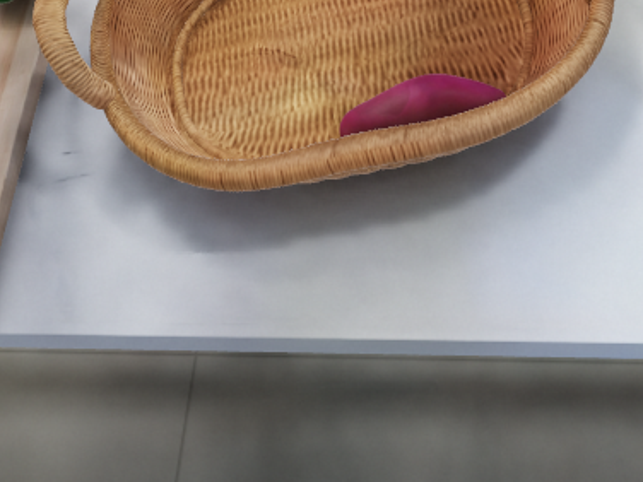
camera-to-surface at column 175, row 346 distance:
66.1 cm.
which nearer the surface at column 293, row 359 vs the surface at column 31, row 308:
The surface at column 31, row 308.
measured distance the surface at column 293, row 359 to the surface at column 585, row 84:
64.5 cm.
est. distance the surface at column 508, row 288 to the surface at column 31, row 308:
32.6 cm.
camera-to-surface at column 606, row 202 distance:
63.9 cm.
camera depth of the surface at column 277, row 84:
72.5 cm.
